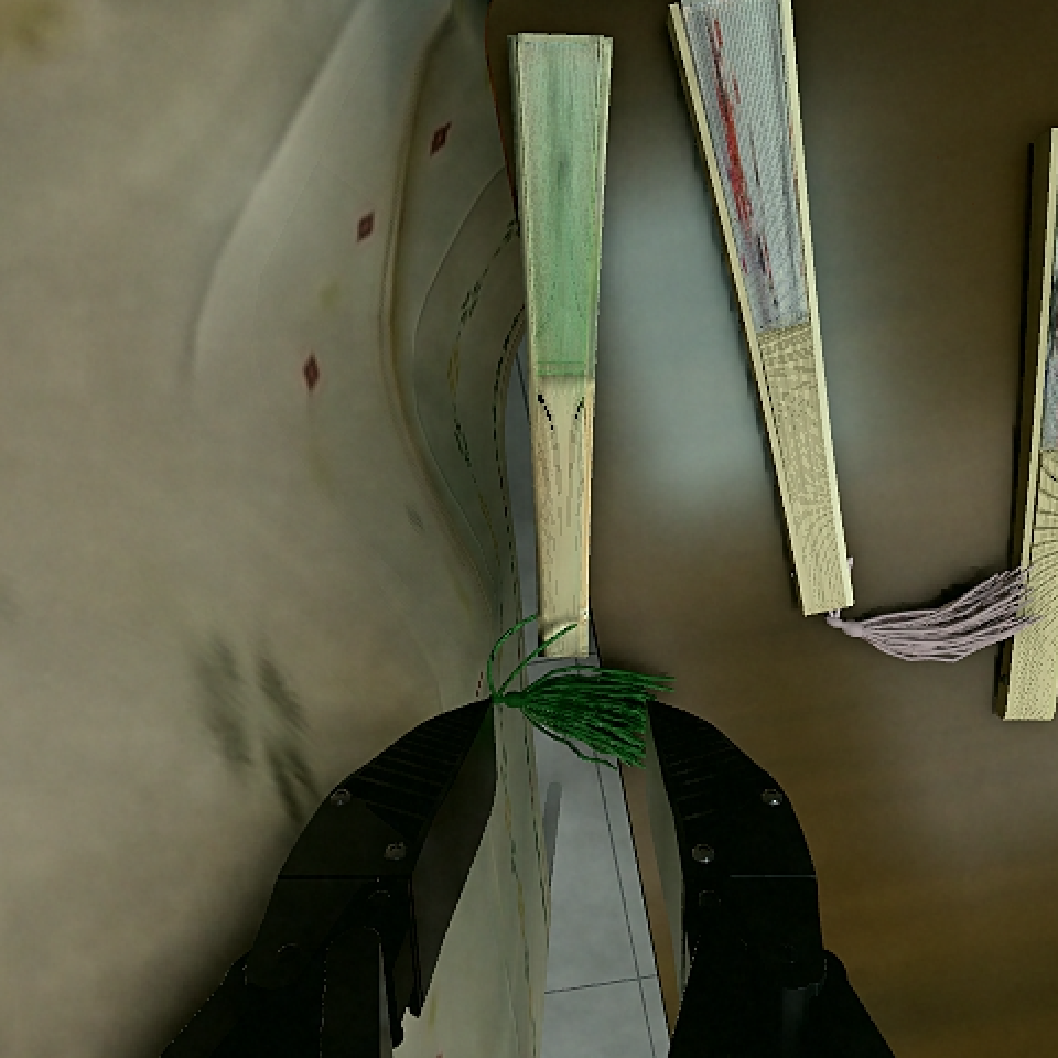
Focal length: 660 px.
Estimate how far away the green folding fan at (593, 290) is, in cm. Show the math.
Physical size ≈ 24.7 cm
Edge pixels: (579, 755), (601, 35)
Size in pixels = √((601 - 579)² + (755 - 35)²) = 720 px
Distance = focal length × physical size / size in pixels = 660 × 24.7 / 720 = 22.6 cm
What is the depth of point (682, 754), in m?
0.144
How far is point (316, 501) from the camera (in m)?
0.238
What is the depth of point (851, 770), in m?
0.269
